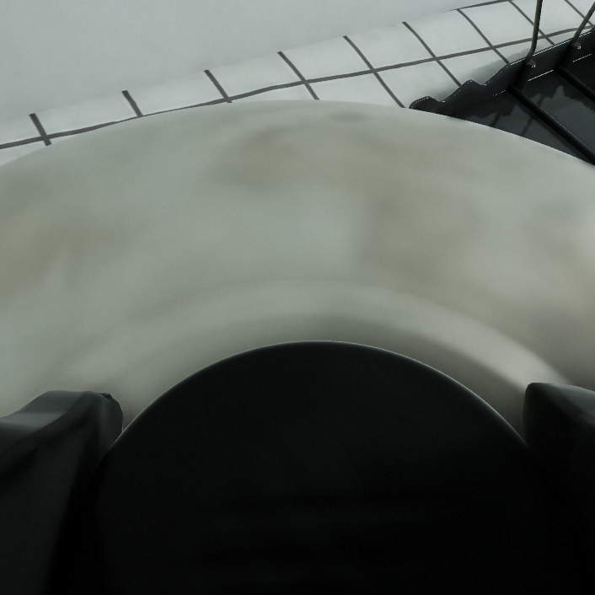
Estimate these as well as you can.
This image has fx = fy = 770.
<question>Which of the spot at pixel 201,533 and the spot at pixel 565,266 is the camera farther from?</question>
<answer>the spot at pixel 565,266</answer>
<question>depth of the spot at pixel 356,370</question>
<answer>0.060 m.</answer>
<question>depth check: the spot at pixel 42,193 vs the spot at pixel 119,418, which is farther</question>
<answer>The farther one is the spot at pixel 42,193.</answer>
<question>Say the depth of the spot at pixel 195,162.</question>
<answer>It's 0.121 m away.</answer>
<question>Guess how far the spot at pixel 406,346 is from the lens.</question>
<answer>It's about 0.097 m away.</answer>
<question>How far do you reckon the spot at pixel 356,370 is from the spot at pixel 201,533?</question>
<answer>About 0.017 m.</answer>
<question>What is the direct line distance between the spot at pixel 406,346 and the spot at pixel 565,266?</question>
<answer>~0.029 m</answer>
<question>Please determine how far apart the spot at pixel 119,418 and the spot at pixel 195,162 are.</question>
<answer>Best guess: 0.061 m.</answer>
